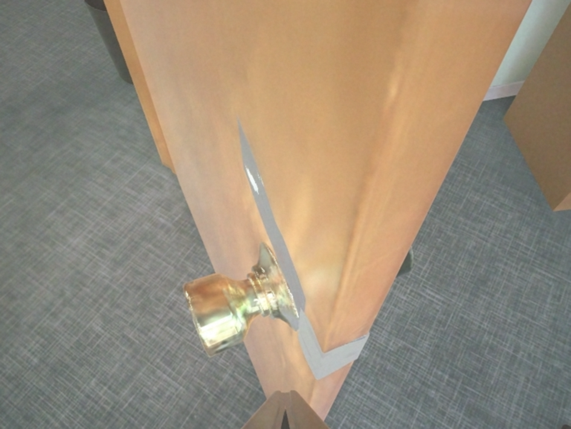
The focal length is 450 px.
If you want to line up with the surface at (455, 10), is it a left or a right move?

right

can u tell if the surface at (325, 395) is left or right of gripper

right

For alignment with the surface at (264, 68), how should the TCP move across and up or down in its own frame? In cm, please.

left: 0.8 cm; up: 6.0 cm

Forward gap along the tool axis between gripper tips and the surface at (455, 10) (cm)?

1.9 cm

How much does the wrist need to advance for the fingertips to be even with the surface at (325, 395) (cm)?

19.3 cm

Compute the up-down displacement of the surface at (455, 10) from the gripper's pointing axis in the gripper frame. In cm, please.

up: 8.8 cm

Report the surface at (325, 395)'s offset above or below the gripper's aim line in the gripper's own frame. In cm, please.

down: 24.3 cm

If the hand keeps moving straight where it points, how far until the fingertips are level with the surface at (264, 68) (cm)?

10.4 cm

